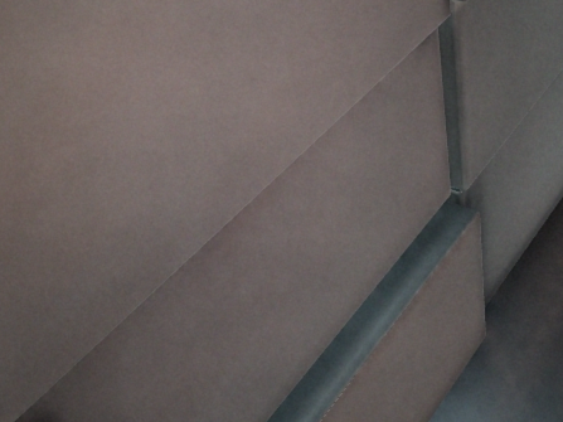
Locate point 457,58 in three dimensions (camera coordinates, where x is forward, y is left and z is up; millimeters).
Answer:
(213, -46, 40)

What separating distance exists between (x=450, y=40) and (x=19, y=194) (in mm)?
132

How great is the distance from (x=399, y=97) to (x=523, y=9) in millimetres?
63

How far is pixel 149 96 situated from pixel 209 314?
2.15 inches

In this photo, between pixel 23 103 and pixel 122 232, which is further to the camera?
pixel 122 232

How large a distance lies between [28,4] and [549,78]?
0.206m

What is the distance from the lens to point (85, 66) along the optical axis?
0.380 ft

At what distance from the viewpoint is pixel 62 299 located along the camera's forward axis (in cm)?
12.6

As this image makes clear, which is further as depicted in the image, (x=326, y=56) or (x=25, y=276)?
(x=326, y=56)

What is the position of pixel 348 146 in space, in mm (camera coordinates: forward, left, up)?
(188, -15, 15)

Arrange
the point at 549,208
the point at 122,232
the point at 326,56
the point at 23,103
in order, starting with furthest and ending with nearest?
the point at 549,208
the point at 326,56
the point at 122,232
the point at 23,103

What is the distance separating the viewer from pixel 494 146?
0.249m

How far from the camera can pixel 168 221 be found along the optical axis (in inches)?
5.45

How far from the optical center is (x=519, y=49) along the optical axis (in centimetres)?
24.3

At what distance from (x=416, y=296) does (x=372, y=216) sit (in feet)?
0.104

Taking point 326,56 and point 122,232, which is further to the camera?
point 326,56

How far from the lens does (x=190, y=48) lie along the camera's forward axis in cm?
13.0

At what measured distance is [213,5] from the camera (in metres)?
0.131

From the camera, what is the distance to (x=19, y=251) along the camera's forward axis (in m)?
0.117

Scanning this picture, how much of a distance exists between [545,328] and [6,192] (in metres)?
0.216

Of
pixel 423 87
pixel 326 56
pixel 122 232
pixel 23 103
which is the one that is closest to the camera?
pixel 23 103

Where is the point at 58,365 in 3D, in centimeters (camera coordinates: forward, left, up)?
(12.9, 3.5, -2.4)

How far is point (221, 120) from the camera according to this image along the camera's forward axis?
141 mm
